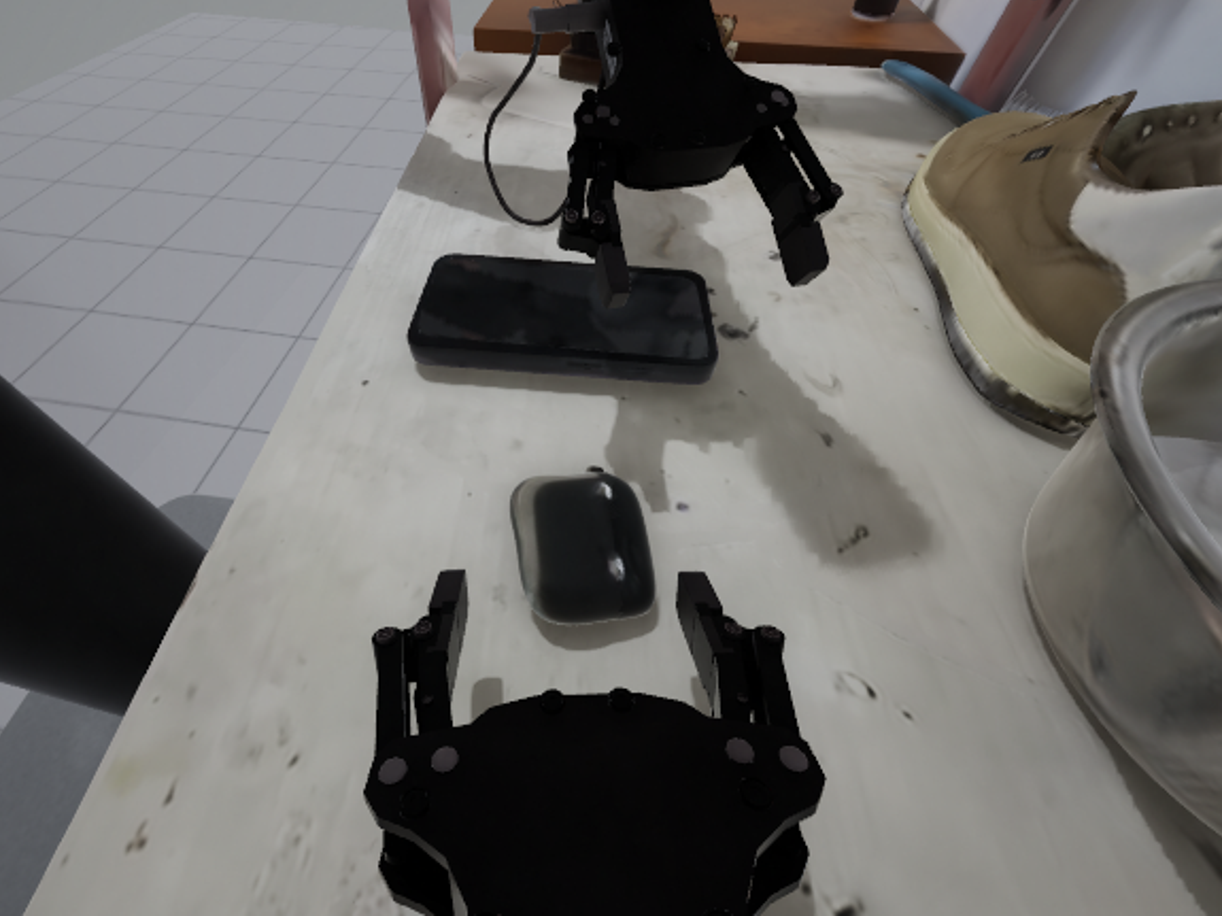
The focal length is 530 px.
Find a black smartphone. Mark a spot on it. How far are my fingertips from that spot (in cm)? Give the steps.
Where the fingertips would meet: at (572, 588), depth: about 17.5 cm
Black smartphone: at (657, 332), depth: about 27.8 cm
Forward = object depth - fingertip depth = 27.8 - 17.5 = 10.3 cm
Right of the fingertips: about 5.0 cm
Down from the fingertips: about -9.9 cm
Distance = sqrt(forward^2 + right^2 + down^2) = sqrt(10.3^2 + 5.0^2 + (-9.9)^2) = 15.1 cm
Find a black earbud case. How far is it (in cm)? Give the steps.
Location: (602, 566)
Opposite edges: (570, 473), (595, 622)
Size in pixels = sqrt((595 - 570)^2 + (622 - 473)^2) = 151 px
Physical size: about 5.8 cm
Depth = focal length * physical size / size in pixels = 530 * 5.8 / 151 = 20.4 cm
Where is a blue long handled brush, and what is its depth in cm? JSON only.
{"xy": [955, 105], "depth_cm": 48.8}
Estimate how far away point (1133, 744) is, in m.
0.169
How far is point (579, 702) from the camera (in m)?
0.119
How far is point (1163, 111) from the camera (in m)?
0.280
